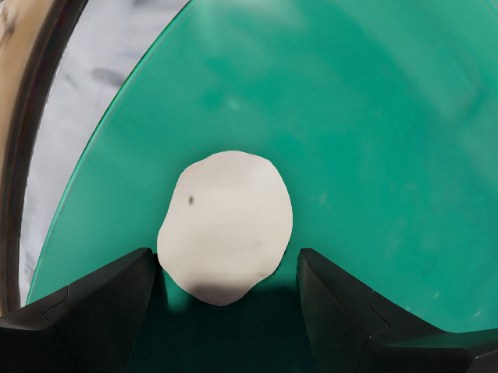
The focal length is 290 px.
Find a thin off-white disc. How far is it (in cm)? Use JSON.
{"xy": [204, 226], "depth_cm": 8.5}
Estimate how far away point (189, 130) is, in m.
0.09
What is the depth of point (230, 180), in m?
0.09
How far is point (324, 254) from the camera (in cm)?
10.1
